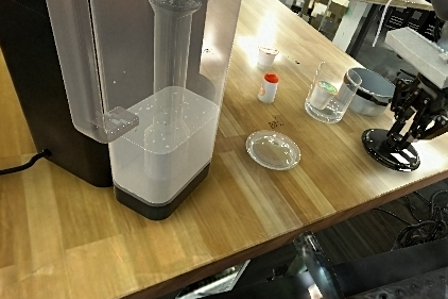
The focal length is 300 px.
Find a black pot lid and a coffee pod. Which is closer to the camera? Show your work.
Black pot lid: pixel (374, 139), depth ≈ 57.7 cm
Coffee pod: pixel (264, 52), depth ≈ 67.9 cm
Compare the depths: 57.7 < 67.9
Closer to the camera: black pot lid
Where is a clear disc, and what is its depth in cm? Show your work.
Location: (285, 149)
Endpoints: (248, 137), (298, 162)
Apparent size = √((298 - 248)² + (162 - 137)²) = 56 px
True size ≈ 9.2 cm
Distance = focal length × true size / apparent size = 300 × 9.2 / 56 = 49.3 cm
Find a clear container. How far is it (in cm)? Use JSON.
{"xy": [327, 82], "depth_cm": 56.1}
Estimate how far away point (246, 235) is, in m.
0.38
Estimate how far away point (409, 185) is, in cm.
55.2
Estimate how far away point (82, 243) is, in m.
0.32
